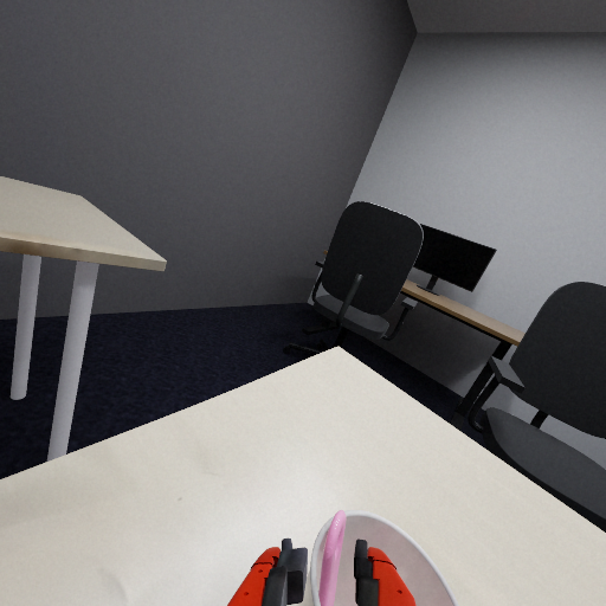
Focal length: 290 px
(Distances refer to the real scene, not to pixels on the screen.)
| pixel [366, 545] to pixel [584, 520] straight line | 44.5 centimetres |
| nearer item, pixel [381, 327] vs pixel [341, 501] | pixel [341, 501] |
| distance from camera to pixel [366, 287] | 161.2 centimetres |
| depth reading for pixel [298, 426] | 33.0 centimetres |
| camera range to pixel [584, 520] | 36.7 centimetres |
